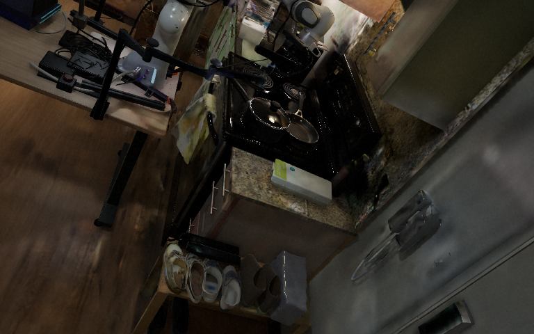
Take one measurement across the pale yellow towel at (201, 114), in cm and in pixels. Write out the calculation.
Physical span ≈ 32.4 cm
Opposite edges: (179, 149), (214, 96)
Apparent span = √((214 - 179)² + (149 - 96)²) = 64 px
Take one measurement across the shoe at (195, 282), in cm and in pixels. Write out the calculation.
Physical span ≈ 20.0 cm
Opposite edges: (195, 255), (196, 303)
Apparent span = √((196 - 195)² + (303 - 255)²) = 48 px
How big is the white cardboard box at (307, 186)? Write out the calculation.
Physical span ≈ 28.7 cm
Opposite edges: (272, 171), (331, 196)
Apparent span = √((331 - 272)² + (196 - 171)²) = 64 px
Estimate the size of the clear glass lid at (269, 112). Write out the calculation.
Physical span ≈ 20.1 cm
Opposite edges: (250, 102), (289, 122)
Apparent span = √((289 - 250)² + (122 - 102)²) = 44 px
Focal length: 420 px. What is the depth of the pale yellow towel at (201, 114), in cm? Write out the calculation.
Depth = focal length × physical span / apparent span = 420 × 32.4 / 64 = 212.6 cm
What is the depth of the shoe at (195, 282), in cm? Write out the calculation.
Depth = focal length × physical span / apparent span = 420 × 20.0 / 48 = 175.0 cm
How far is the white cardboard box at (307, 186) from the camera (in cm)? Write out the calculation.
Depth = focal length × physical span / apparent span = 420 × 28.7 / 64 = 188.3 cm
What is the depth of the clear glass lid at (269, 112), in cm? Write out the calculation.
Depth = focal length × physical span / apparent span = 420 × 20.1 / 44 = 191.9 cm
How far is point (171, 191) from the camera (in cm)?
256.1
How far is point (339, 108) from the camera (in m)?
2.149
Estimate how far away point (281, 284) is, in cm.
178.6
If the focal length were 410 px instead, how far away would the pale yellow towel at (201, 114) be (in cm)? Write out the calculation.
Depth = focal length × physical span / apparent span = 410 × 32.4 / 64 = 207.6 cm
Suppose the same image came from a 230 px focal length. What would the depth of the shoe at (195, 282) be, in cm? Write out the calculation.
Depth = focal length × physical span / apparent span = 230 × 20.0 / 48 = 95.8 cm
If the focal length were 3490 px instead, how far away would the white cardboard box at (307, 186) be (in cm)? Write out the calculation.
Depth = focal length × physical span / apparent span = 3490 × 28.7 / 64 = 1565.0 cm
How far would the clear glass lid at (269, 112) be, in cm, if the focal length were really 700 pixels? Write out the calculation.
Depth = focal length × physical span / apparent span = 700 × 20.1 / 44 = 319.8 cm
